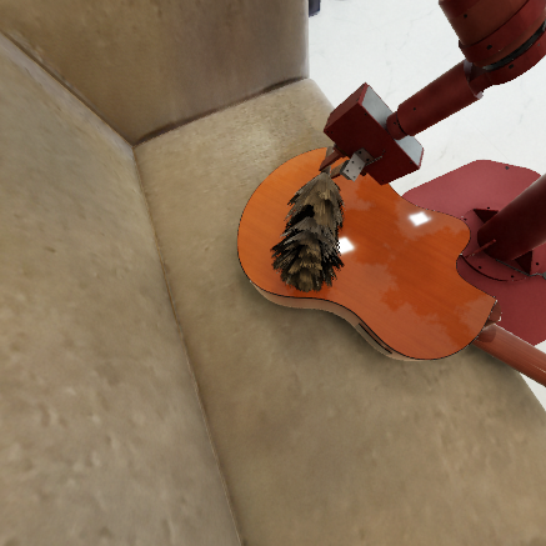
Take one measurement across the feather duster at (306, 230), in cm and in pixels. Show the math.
Real size ≈ 18.7 cm
Edge pixels: (305, 292), (308, 181)
Apparent size = √((308 − 305)² + (292 − 181)²) = 111 px
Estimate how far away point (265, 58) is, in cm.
75.6
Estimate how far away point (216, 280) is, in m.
0.621
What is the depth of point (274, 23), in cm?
69.3
